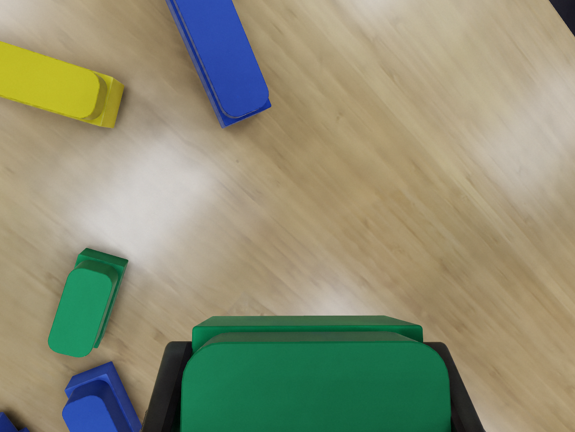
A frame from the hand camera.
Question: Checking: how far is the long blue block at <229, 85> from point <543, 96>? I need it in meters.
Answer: 0.273 m

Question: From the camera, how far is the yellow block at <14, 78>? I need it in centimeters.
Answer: 24.0 cm

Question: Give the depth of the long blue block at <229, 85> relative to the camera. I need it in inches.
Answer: 9.6 in

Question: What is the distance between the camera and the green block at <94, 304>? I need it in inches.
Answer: 11.3 in

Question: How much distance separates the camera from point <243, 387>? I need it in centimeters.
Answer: 9.7 cm

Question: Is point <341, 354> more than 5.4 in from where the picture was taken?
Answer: nope

